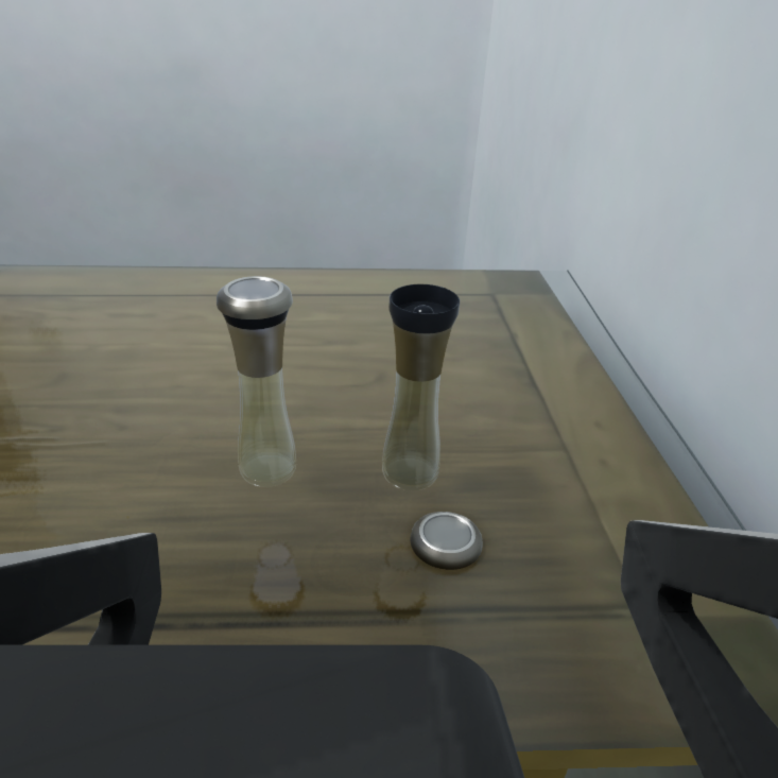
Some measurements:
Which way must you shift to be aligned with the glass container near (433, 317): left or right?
right
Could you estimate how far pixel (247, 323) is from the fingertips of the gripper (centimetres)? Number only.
43.0
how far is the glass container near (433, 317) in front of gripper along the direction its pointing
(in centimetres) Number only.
41.5
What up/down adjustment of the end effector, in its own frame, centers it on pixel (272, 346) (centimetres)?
3.2 down
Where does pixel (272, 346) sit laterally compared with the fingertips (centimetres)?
7.8 left
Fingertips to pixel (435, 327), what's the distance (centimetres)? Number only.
42.4
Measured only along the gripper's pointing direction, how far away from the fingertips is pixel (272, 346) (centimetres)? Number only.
44.0
